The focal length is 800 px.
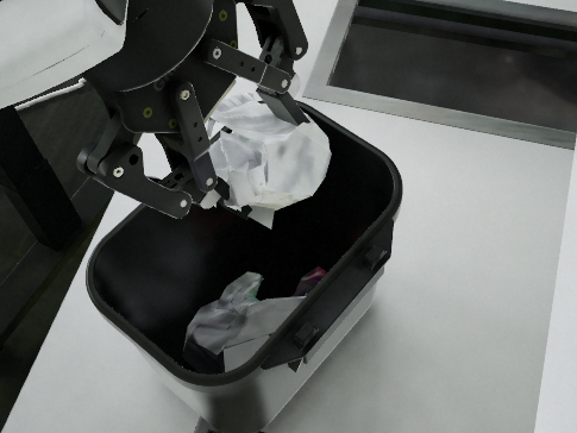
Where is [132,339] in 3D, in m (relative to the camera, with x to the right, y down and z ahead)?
(-0.089, 0.070, 0.457)

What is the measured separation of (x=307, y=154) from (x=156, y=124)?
93 mm

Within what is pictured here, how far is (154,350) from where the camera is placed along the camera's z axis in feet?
1.475

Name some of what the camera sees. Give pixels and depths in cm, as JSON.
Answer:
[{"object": "white crumpled paper", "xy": [271, 170], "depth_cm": 43.0}]

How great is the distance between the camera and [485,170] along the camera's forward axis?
0.694 m

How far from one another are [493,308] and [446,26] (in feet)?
1.588

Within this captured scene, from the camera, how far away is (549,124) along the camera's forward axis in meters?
1.062

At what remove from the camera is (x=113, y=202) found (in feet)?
2.305

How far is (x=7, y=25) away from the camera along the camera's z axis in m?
0.274

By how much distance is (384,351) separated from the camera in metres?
0.616

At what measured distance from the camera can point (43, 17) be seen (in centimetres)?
26.8

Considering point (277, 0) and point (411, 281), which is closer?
point (277, 0)

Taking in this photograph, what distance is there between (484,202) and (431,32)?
0.389 metres

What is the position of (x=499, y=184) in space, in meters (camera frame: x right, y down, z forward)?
(0.180, -0.027, 0.686)

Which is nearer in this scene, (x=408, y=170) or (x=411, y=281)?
(x=411, y=281)

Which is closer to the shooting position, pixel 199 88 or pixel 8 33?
pixel 8 33

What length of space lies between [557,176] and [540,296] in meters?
0.117

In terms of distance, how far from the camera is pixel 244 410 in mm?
511
